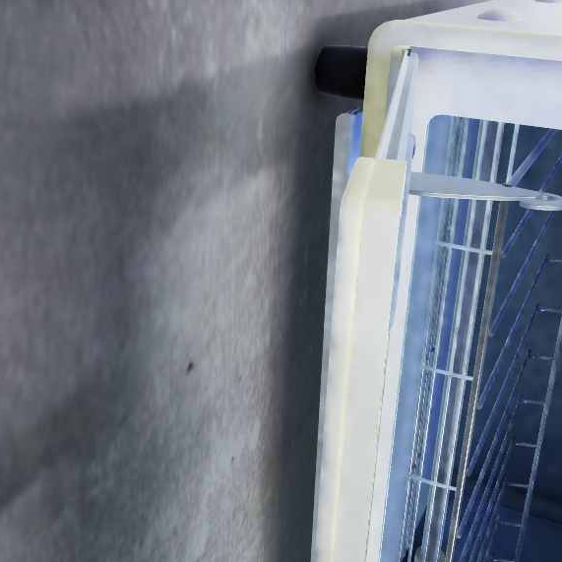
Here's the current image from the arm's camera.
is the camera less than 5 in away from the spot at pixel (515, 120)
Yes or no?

no

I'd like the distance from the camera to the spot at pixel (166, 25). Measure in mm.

That's 189 mm.

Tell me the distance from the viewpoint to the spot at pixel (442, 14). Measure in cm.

The camera is 27.1 cm from the spot at pixel (442, 14).

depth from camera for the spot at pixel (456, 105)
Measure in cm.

Roughly 25.4 cm.

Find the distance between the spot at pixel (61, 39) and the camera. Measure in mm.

The camera is 157 mm from the spot at pixel (61, 39).

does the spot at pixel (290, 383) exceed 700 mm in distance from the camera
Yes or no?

no

